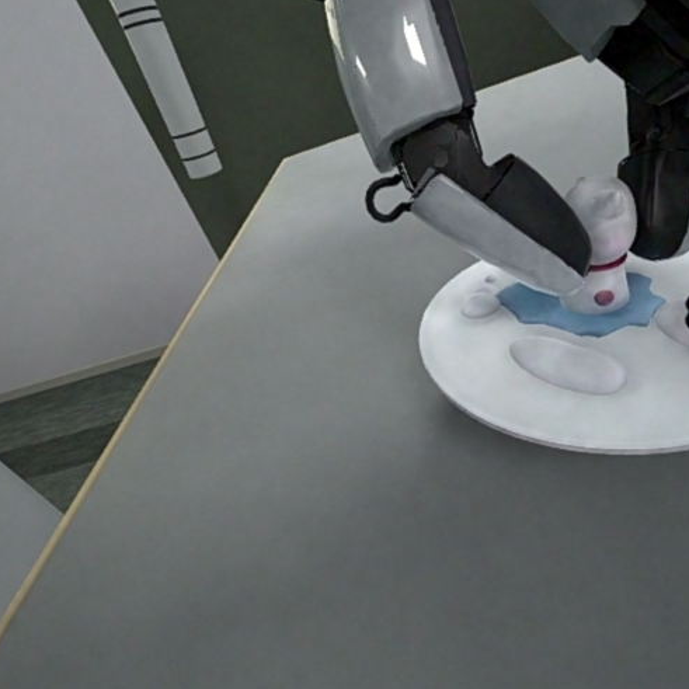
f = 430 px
[request] Check which of point (240,538) and point (258,166) is farther from the camera.
[reply] point (258,166)
[request] Check which of point (293,291) and point (148,577) is farther from the camera.
[reply] point (293,291)
[request] Check which of point (277,306) and point (639,503) is farther from the camera.
[reply] point (277,306)
[request] What's the depth of point (153,647) in this frame? (in centimeters) Round it.
[reply] 14 centimeters
[request] What's the 3D distance point (240,538) to point (639,503)? (in centimeters) Round it.
[reply] 13 centimeters
[request] Can you estimate how far point (153,647) is from point (277,306)? (in centimeters) Round it.
[reply] 21 centimeters
